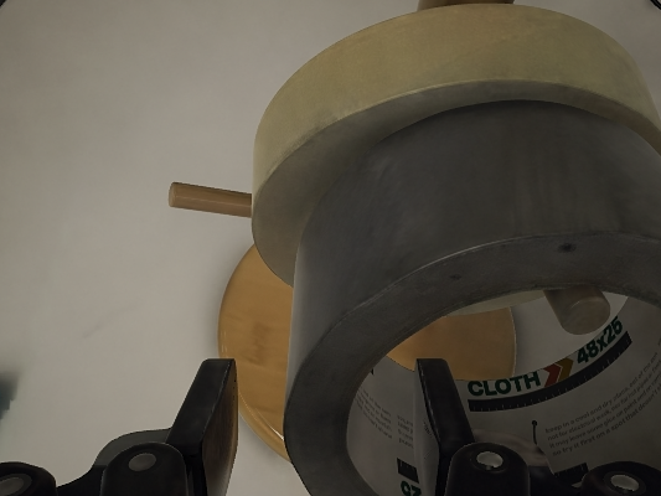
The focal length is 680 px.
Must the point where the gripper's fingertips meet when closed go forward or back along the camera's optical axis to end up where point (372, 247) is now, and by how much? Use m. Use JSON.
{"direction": "back", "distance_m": 0.025}

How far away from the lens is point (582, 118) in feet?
0.47

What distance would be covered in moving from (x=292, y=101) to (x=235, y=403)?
0.07 metres

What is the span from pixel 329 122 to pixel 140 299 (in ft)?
0.86

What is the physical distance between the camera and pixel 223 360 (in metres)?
0.15

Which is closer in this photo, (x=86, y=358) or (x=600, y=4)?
(x=86, y=358)

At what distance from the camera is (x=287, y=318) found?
0.37m

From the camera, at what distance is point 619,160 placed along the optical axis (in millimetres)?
132

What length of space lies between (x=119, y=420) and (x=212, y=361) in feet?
0.77

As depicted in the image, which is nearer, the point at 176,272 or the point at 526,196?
the point at 526,196

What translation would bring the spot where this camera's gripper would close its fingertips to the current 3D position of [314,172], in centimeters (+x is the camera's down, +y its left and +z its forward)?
(-5.1, 0.2, 1.5)

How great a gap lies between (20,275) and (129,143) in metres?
0.11

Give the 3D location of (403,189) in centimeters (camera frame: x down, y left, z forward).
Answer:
(-1.2, -1.4, 13.4)

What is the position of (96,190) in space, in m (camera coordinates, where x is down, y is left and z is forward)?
(-0.035, 0.143, 0.418)

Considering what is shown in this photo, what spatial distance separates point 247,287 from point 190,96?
0.499 ft

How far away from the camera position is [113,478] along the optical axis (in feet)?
0.33

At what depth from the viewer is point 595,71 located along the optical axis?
15.2 cm

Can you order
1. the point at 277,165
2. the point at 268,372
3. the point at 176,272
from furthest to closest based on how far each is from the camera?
the point at 176,272, the point at 268,372, the point at 277,165

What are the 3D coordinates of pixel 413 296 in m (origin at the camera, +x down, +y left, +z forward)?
(0.008, -0.014, 0.118)

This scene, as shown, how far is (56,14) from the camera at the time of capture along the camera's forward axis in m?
0.48

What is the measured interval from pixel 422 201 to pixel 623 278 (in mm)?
37

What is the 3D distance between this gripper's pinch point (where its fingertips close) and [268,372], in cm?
20.9

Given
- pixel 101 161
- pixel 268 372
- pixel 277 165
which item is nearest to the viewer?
pixel 277 165

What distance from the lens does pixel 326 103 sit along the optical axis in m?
0.16

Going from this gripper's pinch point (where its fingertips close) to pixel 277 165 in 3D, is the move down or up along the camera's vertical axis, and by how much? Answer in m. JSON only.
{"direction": "up", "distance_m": 0.053}

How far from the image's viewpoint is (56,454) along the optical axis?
34.7cm

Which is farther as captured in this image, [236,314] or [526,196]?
[236,314]
